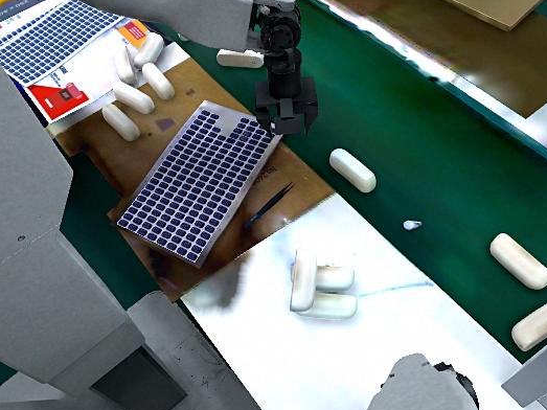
Question: In this picture, how far from the camera is the white rounded block at x=126, y=59?
Answer: Maybe 118.1 cm.

Question: Does the gap between the lens and the white rounded bar at x=518, y=257 exceed 200 cm? Answer yes or no.
Answer: No.

Question: Is the distance from the camera to the dark blue label sheet at x=219, y=182 greater than the distance to the point at x=507, y=244? Answer yes or no.
Answer: Yes.

Question: The point at x=156, y=229 or the point at x=385, y=58, which one's closer?
Answer: The point at x=156, y=229 is the nearer one.

Question: From where this photo was taken, how far away is the point at x=515, y=214?
Answer: I'd estimate 93.1 cm.

Question: At what distance from the camera does the point at x=72, y=296 appear?
Answer: The depth is 67.7 cm.

